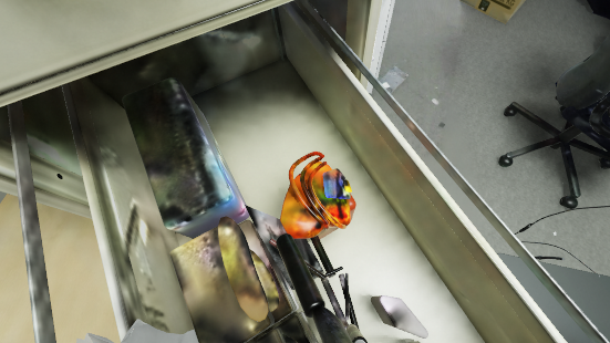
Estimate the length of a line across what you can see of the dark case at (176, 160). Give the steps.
True size ≈ 10.8 cm
Edge pixels: (146, 173), (217, 145)
Apparent size = √((217 − 146)² + (173 − 145)²) = 76 px
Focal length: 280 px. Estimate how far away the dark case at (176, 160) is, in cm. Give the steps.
Depth = focal length × true size ÷ apparent size = 280 × 10.8 ÷ 76 = 39.8 cm
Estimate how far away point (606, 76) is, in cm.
110.9
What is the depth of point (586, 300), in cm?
67.9
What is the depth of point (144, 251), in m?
0.323
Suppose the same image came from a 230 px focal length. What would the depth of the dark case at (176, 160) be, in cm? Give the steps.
Depth = focal length × true size ÷ apparent size = 230 × 10.8 ÷ 76 = 32.7 cm
